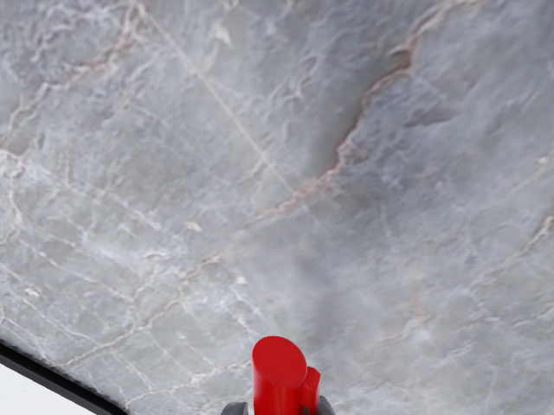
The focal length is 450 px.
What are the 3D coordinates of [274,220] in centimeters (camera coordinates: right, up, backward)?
(-0.1, -0.4, -13.5)

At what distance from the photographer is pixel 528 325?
0.142m

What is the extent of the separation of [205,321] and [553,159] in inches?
4.63

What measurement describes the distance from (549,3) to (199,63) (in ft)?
0.262

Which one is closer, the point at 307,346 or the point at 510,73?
the point at 510,73

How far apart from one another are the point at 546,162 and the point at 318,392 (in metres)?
0.080

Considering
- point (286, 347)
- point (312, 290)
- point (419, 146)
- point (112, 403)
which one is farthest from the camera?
point (112, 403)

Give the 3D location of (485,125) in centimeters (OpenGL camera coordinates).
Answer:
(5.1, 2.0, -11.3)

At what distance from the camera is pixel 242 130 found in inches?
4.80

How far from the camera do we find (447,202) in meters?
0.125

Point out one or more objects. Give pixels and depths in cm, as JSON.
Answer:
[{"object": "red capped marker", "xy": [287, 380], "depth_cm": 8.8}]

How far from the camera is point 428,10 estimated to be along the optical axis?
4.00 inches

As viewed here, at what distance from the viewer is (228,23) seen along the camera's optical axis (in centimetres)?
10.8

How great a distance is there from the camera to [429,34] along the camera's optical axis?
10.4cm

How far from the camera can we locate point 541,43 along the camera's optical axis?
0.335 ft

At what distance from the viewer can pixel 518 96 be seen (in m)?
0.108

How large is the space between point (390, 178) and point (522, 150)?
0.107 ft
